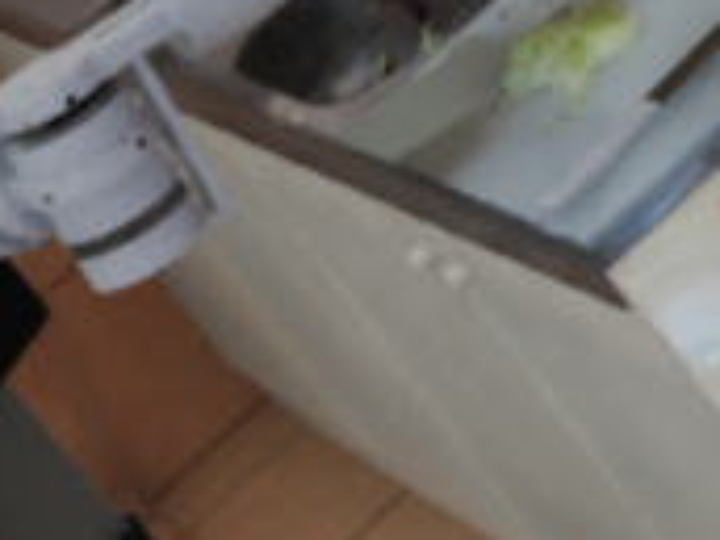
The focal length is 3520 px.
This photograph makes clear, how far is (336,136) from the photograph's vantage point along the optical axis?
341.0 centimetres

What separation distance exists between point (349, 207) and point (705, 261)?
0.880 m

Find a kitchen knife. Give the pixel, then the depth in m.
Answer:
(609, 148), 2.977 m

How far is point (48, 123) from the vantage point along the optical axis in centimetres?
268.8

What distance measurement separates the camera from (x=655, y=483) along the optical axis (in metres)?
3.349

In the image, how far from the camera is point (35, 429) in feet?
10.216

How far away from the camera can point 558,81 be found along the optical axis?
316.6 centimetres

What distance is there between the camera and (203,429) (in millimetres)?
5039

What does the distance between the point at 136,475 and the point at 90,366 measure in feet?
0.588

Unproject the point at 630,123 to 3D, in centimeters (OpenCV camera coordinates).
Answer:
(22.9, -12.4, 298.9)

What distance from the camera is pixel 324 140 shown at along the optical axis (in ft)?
11.221

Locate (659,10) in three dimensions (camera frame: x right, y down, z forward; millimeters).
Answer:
(269, -234, 3173)

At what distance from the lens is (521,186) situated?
10.041 ft
